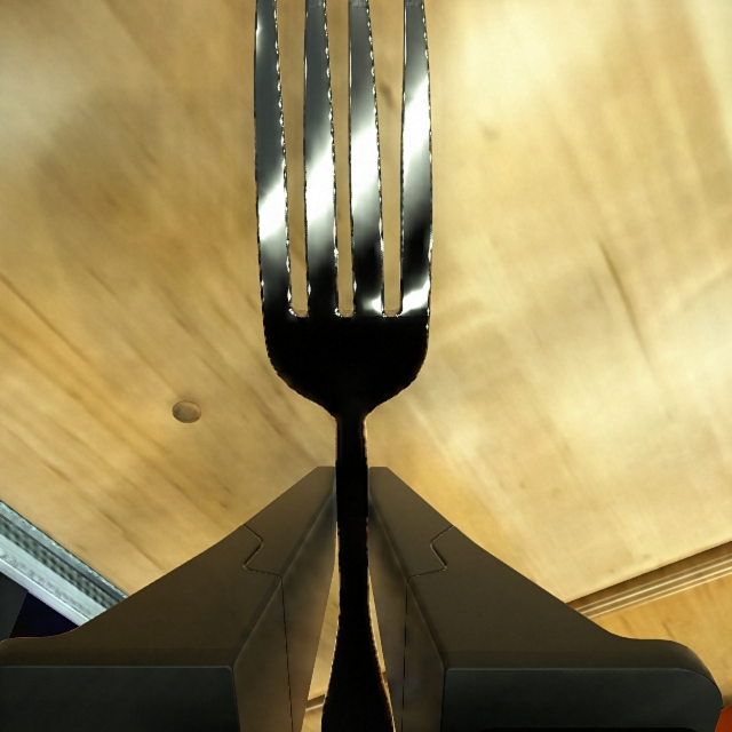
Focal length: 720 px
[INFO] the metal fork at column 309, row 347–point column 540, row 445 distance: 8.5cm.
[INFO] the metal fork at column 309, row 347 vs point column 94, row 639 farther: The metal fork at column 309, row 347.
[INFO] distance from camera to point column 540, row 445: 17.2cm.
